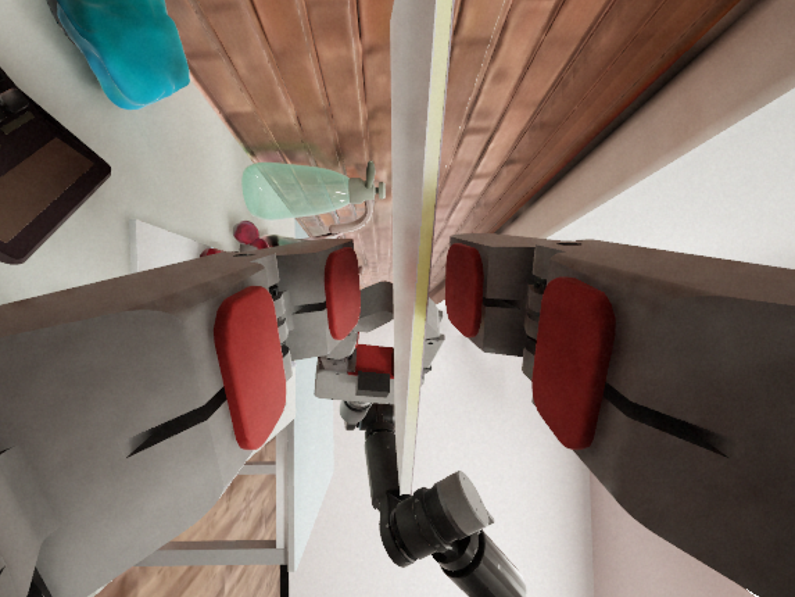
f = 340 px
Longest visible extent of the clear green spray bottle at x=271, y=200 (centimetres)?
Somewhere around 20 cm.
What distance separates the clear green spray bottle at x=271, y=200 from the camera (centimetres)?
About 65 cm from the camera.
